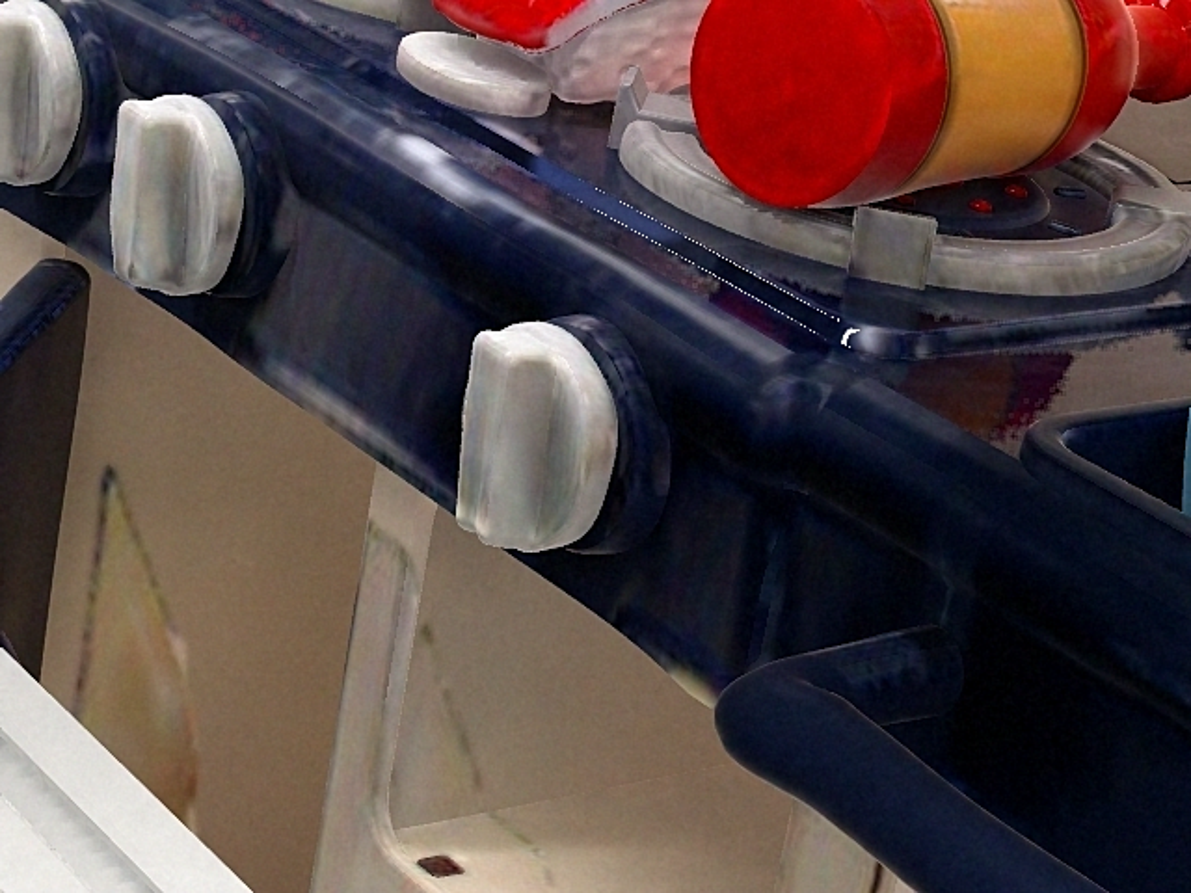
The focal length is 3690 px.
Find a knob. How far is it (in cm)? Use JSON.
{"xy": [535, 373], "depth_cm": 45.6}
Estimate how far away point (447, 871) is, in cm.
53.4
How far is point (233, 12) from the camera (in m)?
0.553
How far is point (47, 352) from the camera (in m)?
0.563
